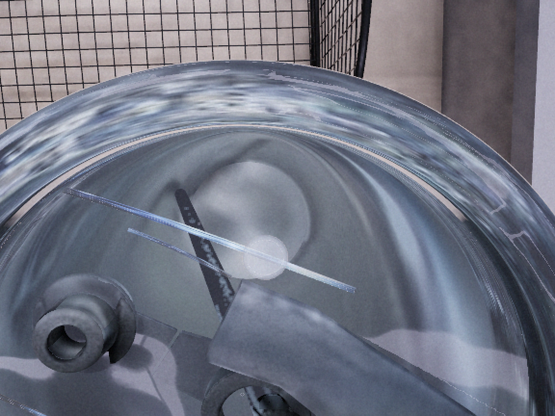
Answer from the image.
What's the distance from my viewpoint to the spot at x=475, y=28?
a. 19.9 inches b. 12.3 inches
b. 12.3 inches
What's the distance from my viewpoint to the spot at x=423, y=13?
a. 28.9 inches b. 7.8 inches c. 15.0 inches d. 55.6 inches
c. 15.0 inches
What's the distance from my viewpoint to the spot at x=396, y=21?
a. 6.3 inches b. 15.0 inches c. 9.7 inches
b. 15.0 inches
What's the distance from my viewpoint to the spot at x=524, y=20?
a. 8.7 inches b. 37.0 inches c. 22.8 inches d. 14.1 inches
a. 8.7 inches
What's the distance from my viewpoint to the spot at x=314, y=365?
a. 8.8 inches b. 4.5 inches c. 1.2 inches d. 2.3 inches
d. 2.3 inches
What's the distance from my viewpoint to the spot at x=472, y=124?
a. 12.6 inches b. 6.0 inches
a. 12.6 inches
